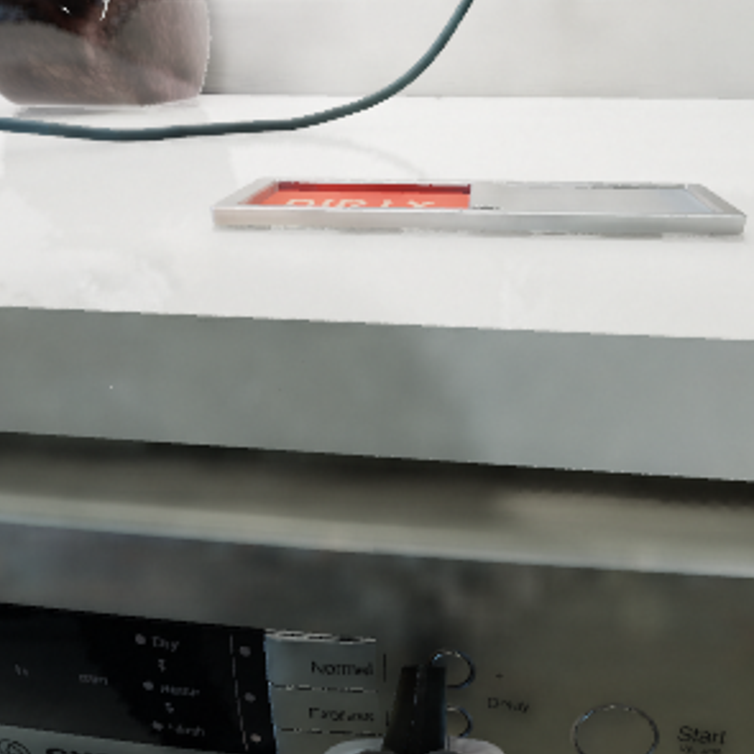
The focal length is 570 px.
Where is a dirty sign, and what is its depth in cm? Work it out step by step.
Pixel: (543, 200)
Edge pixels: (219, 201), (735, 209)
Size in pixels = √((735 - 219)² + (209 - 201)²) = 516 px
Real size ≈ 17.5 cm
Distance = focal length × real size / size in pixels = 570 × 17.5 / 516 = 19.3 cm
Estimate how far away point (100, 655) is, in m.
0.153
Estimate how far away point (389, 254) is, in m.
0.172
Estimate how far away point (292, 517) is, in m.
0.145
